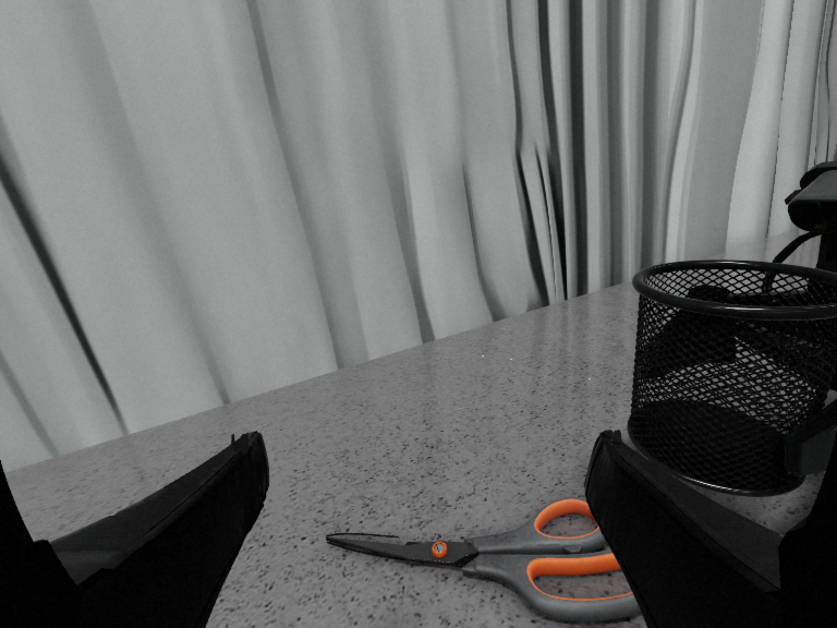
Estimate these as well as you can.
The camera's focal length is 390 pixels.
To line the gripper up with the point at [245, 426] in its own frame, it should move 19.8 centimeters to the left and 18.4 centimeters down.
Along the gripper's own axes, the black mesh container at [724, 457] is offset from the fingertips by 16.2 centimeters to the right, 6.0 centimeters down and 7.1 centimeters forward.
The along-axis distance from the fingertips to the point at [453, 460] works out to 17.5 centimeters.
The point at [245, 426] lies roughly 38.3 centimeters from the fingertips.
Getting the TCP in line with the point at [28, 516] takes 34.5 centimeters to the left and 19.9 centimeters down.
